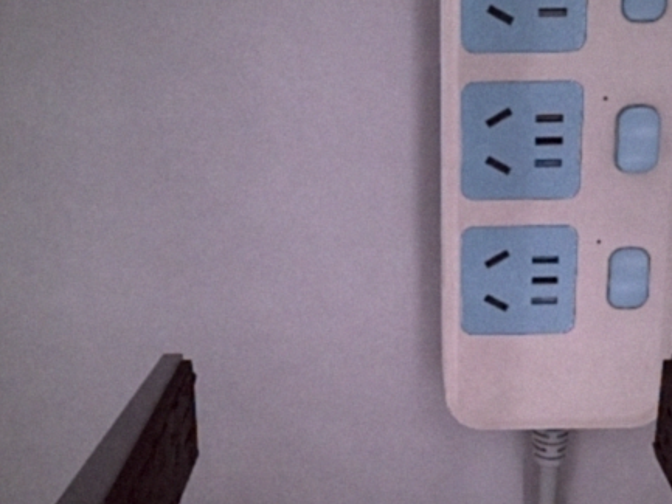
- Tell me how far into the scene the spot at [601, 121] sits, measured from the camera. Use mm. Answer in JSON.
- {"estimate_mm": 246}
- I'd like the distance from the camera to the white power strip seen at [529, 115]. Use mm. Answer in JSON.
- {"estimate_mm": 247}
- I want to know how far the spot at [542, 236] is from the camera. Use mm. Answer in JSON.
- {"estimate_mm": 258}
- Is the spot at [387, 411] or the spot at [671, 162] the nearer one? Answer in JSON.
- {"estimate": "spot at [671, 162]"}
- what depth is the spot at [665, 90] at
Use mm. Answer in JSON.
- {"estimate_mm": 242}
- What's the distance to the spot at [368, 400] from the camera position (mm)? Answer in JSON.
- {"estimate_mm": 309}
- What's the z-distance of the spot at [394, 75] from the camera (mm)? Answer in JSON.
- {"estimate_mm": 274}
